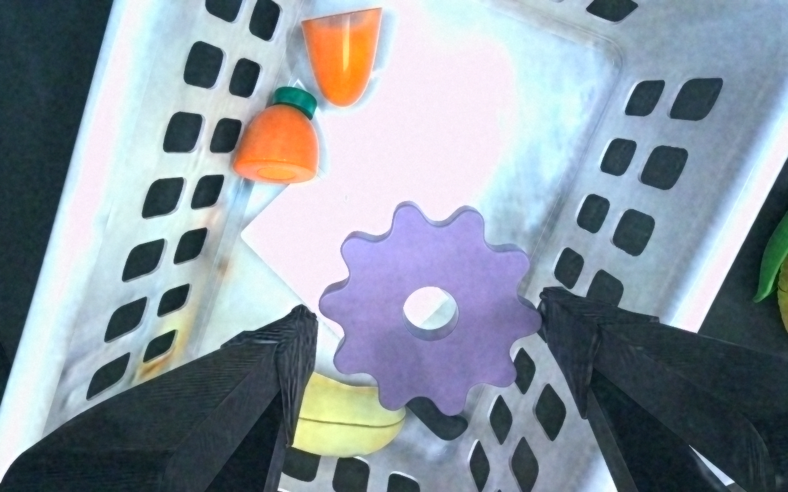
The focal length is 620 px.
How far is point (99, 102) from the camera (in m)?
0.182
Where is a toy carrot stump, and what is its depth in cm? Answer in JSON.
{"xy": [286, 153], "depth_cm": 25.8}
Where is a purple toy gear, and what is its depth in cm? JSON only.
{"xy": [446, 382], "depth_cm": 15.0}
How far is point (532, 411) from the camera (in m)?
0.253
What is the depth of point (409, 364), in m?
0.150
